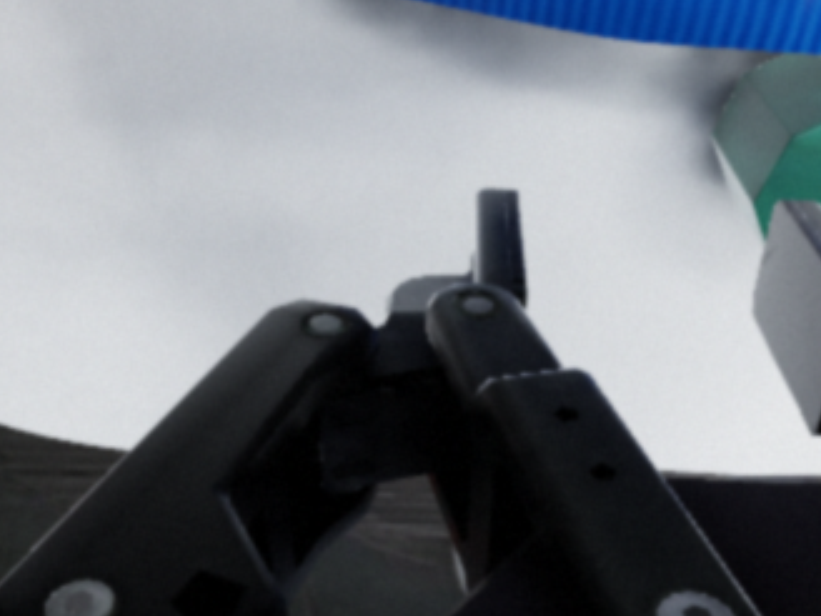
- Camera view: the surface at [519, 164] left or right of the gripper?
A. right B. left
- B
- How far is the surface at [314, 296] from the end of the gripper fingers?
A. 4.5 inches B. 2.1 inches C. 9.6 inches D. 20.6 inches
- A
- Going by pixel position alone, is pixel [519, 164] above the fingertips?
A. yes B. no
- A
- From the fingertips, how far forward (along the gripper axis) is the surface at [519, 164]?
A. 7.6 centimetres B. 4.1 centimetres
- A
